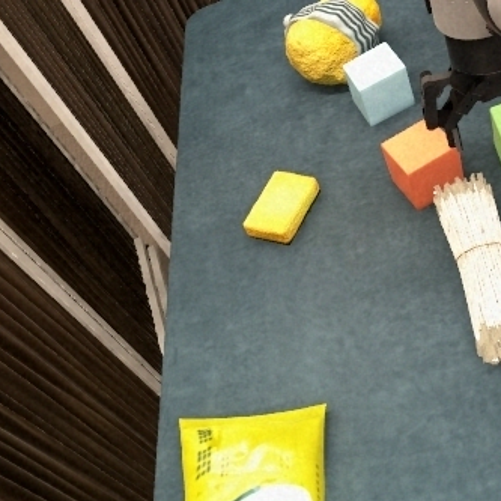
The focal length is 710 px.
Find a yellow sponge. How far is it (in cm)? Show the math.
Location: (270, 214)
Endpoints: (263, 240), (300, 175)
Size in the image = sqrt((300 - 263)**2 + (240 - 175)**2) = 75 px
True size ~ 10.5 cm
Depth = focal length * true size / size in the image = 710 * 10.5 / 75 = 99.4 cm
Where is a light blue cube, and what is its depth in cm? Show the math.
Location: (381, 71)
Endpoints: (364, 54), (395, 114)
Size in the image = sqrt((395 - 364)**2 + (114 - 54)**2) = 68 px
True size ~ 9.5 cm
Depth = focal length * true size / size in the image = 710 * 9.5 / 68 = 99.2 cm
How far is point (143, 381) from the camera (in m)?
1.541
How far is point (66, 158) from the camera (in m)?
1.755
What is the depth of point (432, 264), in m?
0.854
